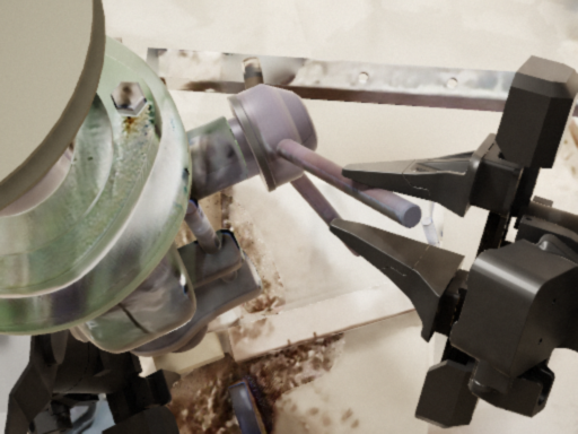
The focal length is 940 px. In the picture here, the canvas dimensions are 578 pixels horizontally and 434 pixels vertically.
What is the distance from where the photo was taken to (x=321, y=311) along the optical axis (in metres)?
0.870

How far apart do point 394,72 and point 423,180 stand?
60.7cm

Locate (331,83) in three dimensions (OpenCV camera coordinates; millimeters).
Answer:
(47, -149, 1044)

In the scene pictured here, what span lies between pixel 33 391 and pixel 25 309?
23.2cm

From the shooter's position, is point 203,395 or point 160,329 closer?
point 160,329

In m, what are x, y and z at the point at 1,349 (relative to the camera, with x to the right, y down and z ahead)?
(-0.184, 0.085, 0.602)

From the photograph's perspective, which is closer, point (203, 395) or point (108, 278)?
point (108, 278)

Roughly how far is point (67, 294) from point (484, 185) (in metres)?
0.197

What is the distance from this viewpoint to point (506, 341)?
394 mm

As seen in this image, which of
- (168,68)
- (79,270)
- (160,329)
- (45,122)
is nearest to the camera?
(45,122)

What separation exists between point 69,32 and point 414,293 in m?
0.250

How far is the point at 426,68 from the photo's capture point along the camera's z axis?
1050mm

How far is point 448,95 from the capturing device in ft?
3.409

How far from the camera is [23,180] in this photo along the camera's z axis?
287mm

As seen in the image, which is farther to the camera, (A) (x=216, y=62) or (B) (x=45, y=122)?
(A) (x=216, y=62)

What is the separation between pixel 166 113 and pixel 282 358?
1.617ft

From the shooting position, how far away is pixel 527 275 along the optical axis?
390 millimetres

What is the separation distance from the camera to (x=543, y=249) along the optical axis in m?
0.417

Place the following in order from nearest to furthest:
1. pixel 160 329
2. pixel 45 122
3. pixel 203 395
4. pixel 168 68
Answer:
pixel 45 122 → pixel 160 329 → pixel 203 395 → pixel 168 68

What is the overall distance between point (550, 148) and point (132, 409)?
46.4 centimetres

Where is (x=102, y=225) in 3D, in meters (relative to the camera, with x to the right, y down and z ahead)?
(-0.077, 0.003, 0.385)

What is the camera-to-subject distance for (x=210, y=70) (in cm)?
104.9

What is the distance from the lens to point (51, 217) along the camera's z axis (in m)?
0.383
